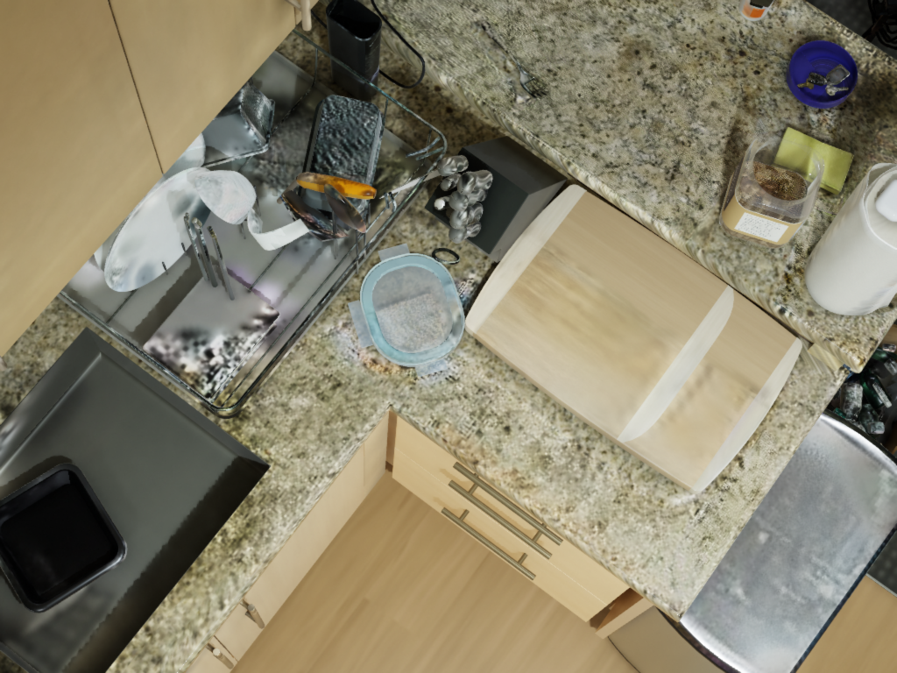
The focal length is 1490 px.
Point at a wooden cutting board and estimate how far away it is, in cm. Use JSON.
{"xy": [645, 316], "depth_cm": 243.9}
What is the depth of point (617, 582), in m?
2.577
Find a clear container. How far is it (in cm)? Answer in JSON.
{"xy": [766, 203], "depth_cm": 225.0}
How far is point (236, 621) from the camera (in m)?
2.627
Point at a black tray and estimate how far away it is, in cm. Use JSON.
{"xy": [52, 525], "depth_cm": 244.3}
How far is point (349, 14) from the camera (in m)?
2.413
